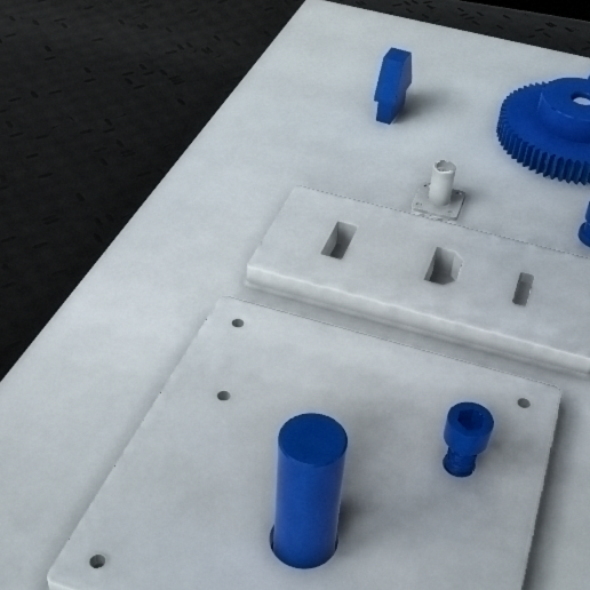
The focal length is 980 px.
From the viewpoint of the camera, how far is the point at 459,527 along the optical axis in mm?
251

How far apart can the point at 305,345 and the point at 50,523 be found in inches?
3.53

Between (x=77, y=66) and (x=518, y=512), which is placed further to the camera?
(x=77, y=66)

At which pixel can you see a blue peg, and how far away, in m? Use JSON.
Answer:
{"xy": [305, 465], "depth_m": 0.215}

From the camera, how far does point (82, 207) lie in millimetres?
367

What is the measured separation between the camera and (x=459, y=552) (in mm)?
245

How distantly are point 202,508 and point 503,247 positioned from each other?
0.480 ft

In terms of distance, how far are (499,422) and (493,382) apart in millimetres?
16

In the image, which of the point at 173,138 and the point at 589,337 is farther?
the point at 173,138

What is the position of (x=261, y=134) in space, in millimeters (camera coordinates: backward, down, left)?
(-396, -65, 13)

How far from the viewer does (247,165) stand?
380 millimetres

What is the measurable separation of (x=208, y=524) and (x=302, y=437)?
0.151 ft

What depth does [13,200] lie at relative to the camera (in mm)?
369

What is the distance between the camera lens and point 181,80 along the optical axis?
1.435 feet

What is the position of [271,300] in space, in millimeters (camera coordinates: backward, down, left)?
(-324, 2, 8)

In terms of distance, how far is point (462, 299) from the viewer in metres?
0.316

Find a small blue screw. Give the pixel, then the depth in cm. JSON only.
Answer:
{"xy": [476, 427], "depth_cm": 25.8}

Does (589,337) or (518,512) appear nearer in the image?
(518,512)

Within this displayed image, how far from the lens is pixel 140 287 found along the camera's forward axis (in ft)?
1.069
